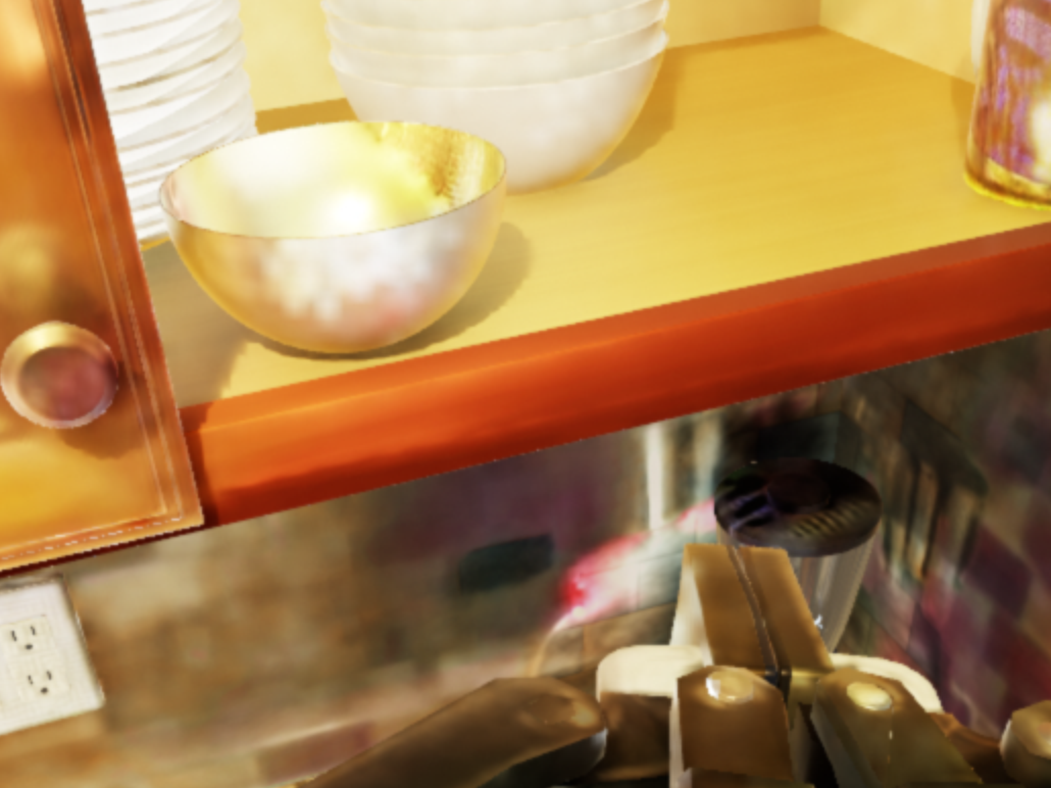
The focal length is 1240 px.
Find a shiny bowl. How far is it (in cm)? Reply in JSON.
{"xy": [266, 252], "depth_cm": 38.7}
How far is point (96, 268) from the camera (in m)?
0.34
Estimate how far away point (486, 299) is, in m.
0.48
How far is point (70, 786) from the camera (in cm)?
94.8
